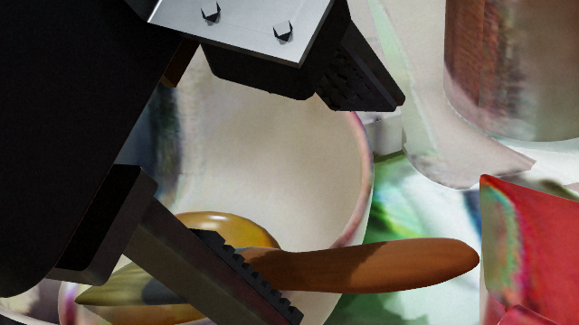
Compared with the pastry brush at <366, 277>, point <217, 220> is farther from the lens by 155 millimeters.
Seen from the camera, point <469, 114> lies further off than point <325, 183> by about 82 millimeters.
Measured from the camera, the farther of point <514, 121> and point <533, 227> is point <514, 121>.
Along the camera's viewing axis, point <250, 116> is 515 millimeters out.
